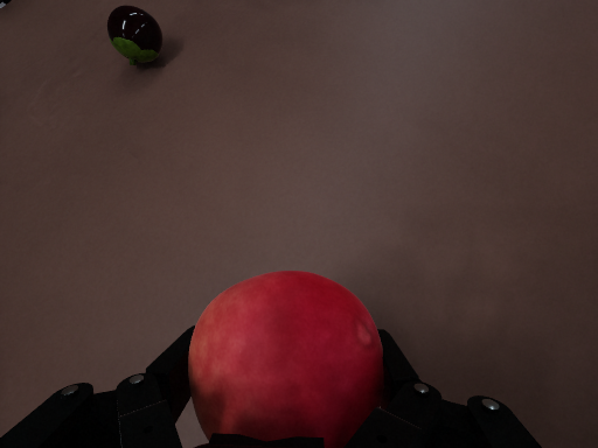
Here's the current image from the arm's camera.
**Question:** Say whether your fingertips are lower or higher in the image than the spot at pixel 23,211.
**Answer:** lower

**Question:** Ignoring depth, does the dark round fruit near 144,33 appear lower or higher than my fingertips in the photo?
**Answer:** higher

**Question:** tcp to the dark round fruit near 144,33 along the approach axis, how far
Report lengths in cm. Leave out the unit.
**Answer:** 22.4

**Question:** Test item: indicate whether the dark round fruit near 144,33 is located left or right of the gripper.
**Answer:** left

